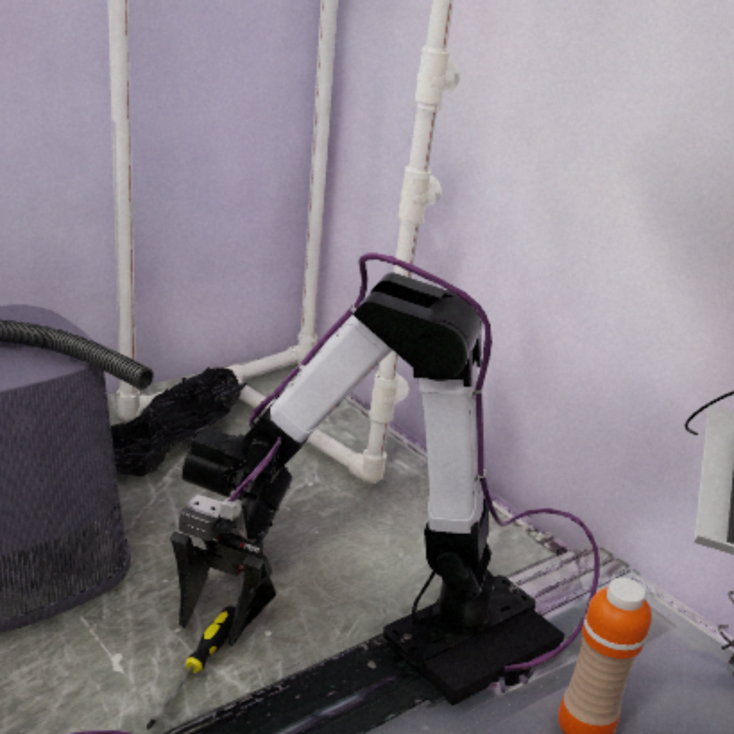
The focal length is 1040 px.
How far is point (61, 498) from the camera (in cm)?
118.3
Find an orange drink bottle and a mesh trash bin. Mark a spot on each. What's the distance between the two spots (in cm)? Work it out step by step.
Orange drink bottle: at (600, 670), depth ≈ 108.9 cm
Mesh trash bin: at (8, 400), depth ≈ 109.1 cm
Offset across the image ≈ 68.5 cm
Depth offset = 109.1 - 108.9 = 0.2 cm
Distance = sqrt(offset across the image^2 + depth offset^2) = sqrt(68.5^2 + 0.2^2) = 68.5 cm
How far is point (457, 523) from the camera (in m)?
1.174
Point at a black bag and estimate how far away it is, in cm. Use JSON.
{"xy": [185, 416], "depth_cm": 160.8}
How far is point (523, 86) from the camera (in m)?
1.385
